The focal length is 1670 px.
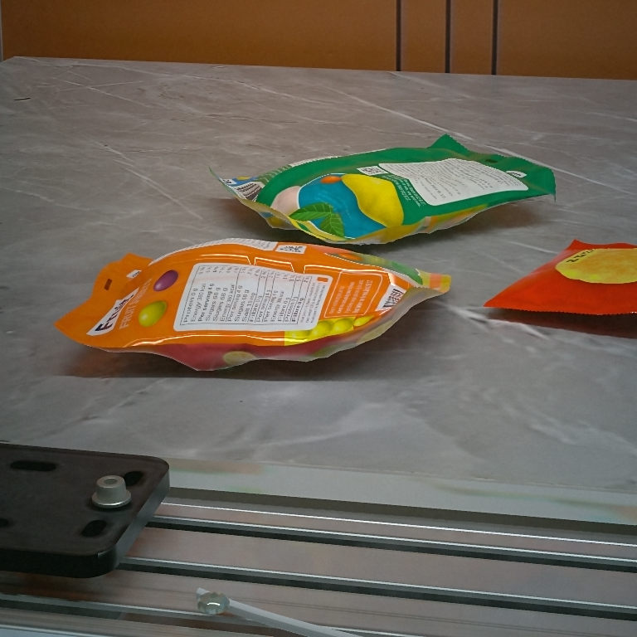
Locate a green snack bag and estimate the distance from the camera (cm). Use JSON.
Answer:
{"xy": [334, 187], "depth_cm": 83.7}

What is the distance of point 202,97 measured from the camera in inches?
45.67

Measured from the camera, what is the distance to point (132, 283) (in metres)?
0.718

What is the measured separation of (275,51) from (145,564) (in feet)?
2.640

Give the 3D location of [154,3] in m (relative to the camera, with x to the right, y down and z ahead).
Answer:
(-0.128, -0.245, 1.301)

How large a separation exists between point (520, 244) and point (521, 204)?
7.2 centimetres

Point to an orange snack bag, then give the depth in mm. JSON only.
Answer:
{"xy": [245, 299], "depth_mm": 679}

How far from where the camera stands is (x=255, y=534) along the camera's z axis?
56.6 centimetres

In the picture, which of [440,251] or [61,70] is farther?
[61,70]

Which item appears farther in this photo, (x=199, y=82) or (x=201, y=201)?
(x=199, y=82)

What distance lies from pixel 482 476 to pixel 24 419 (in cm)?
17.9

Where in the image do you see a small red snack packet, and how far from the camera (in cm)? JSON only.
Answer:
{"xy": [609, 274], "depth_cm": 72.7}

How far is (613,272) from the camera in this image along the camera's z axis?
728 millimetres

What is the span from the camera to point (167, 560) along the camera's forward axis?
0.539 m

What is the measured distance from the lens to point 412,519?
0.594 m

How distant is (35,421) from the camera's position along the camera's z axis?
0.638 meters

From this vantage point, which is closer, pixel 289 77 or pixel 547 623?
pixel 547 623

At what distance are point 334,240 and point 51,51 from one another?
2.008 feet

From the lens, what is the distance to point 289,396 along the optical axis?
0.656m

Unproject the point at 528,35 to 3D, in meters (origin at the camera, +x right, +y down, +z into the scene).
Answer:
(0.157, -0.211, 1.246)
